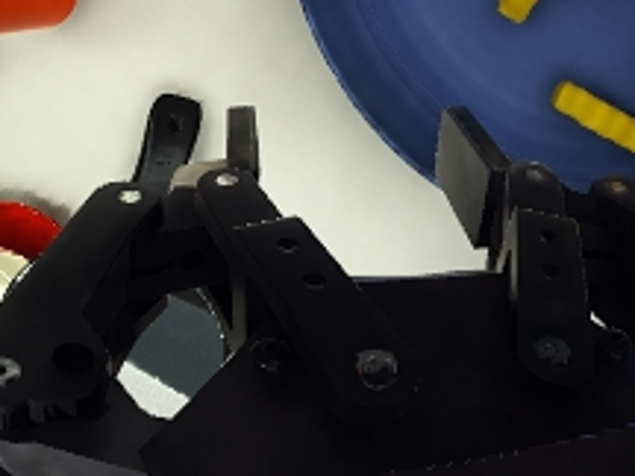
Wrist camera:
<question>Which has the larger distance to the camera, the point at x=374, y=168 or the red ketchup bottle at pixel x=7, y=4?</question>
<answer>point at x=374, y=168</answer>
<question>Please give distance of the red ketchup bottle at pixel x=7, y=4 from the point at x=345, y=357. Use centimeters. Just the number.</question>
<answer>19.8</answer>
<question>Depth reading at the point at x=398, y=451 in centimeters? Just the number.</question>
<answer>7.6</answer>
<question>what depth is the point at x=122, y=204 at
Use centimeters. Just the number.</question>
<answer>11.4</answer>
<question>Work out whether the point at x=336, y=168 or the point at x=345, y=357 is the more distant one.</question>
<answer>point at x=336, y=168</answer>
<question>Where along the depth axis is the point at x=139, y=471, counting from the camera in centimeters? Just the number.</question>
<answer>7.7</answer>
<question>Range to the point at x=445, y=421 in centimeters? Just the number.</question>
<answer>8.0</answer>
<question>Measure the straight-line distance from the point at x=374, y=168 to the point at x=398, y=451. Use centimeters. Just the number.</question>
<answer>20.1</answer>
